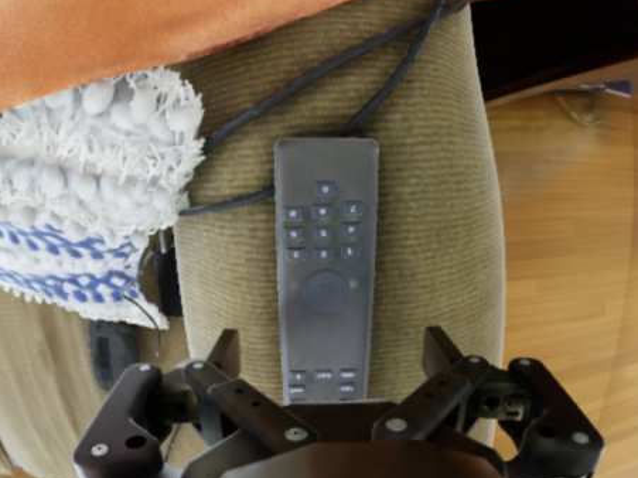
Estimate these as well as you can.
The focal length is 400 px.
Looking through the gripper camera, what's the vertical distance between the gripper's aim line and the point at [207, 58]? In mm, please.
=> 143 up
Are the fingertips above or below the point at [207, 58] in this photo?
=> below
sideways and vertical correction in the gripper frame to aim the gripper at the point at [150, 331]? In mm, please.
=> 231 left; 120 down
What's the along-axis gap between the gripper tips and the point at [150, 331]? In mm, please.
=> 283
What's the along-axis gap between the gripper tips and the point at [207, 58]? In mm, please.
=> 23
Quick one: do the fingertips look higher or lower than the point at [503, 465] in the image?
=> higher
